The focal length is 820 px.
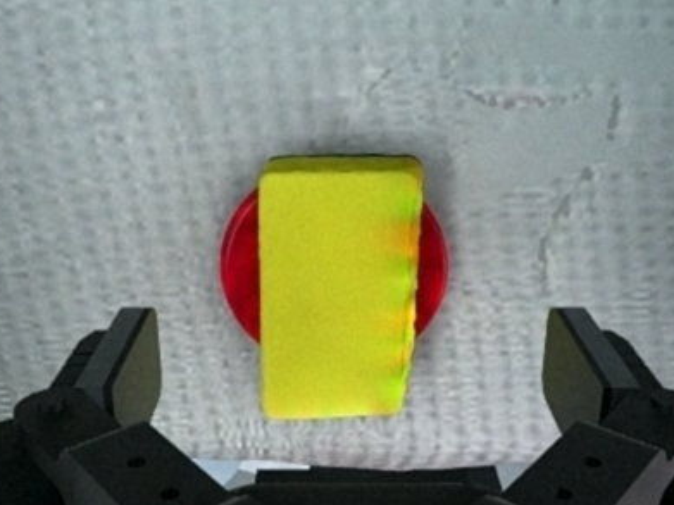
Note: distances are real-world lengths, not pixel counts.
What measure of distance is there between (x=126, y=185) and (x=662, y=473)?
0.272 meters

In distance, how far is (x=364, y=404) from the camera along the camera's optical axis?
335 mm

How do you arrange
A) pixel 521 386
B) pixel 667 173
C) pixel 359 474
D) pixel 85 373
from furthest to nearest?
pixel 359 474 → pixel 521 386 → pixel 667 173 → pixel 85 373

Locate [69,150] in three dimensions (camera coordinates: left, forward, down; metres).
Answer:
(0.112, 0.339, -0.042)

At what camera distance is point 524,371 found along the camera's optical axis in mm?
378

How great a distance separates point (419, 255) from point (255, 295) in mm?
72

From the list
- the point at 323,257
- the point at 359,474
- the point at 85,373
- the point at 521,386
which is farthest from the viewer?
the point at 359,474

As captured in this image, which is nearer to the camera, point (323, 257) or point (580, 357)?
point (580, 357)

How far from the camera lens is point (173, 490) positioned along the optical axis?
0.344ft

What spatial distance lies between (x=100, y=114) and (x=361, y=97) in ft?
0.351

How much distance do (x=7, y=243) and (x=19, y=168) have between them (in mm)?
35

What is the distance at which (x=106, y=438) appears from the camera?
0.379 ft

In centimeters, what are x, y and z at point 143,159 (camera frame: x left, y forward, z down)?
(8.1, 34.1, -3.9)

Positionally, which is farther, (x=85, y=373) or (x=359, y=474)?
(x=359, y=474)

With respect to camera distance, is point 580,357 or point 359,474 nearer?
point 580,357

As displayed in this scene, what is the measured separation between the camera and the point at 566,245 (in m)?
0.356

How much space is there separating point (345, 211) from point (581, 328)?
153 millimetres

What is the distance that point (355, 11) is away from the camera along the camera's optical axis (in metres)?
0.321

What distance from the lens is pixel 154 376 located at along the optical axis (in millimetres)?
174

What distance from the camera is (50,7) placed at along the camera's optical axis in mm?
319

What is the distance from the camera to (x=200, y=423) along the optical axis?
0.386 m

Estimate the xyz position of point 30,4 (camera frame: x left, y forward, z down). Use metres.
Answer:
(0.120, 0.319, -0.097)

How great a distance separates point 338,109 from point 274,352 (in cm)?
10.2
